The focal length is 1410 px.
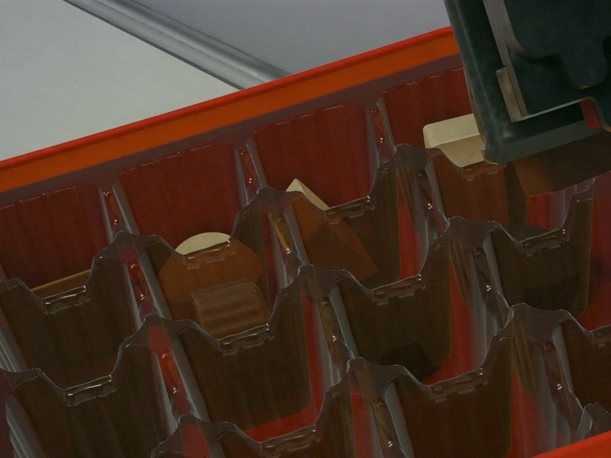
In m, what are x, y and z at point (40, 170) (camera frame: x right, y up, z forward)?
(-0.079, 0.017, 0.419)

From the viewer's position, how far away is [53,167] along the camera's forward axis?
420mm

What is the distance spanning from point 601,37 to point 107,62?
0.388 m

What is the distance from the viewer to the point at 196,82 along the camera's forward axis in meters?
0.559

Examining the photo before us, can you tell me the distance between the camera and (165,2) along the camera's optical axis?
66.0cm

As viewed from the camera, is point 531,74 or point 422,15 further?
point 422,15

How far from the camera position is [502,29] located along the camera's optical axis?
226 millimetres

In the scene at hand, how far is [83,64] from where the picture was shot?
1.932 ft

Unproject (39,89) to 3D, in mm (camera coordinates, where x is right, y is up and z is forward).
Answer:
(-109, 57, 578)

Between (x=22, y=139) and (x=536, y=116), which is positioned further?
(x=22, y=139)

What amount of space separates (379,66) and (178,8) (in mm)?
237

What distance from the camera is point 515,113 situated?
23.4 cm

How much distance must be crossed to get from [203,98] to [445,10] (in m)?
0.108

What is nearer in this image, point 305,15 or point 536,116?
point 536,116

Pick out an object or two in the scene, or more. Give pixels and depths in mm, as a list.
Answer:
- red chocolate box (410, 49): 434 mm

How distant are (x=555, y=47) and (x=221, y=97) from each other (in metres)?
0.210

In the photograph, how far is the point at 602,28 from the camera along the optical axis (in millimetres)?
223

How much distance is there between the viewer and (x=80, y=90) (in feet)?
1.871
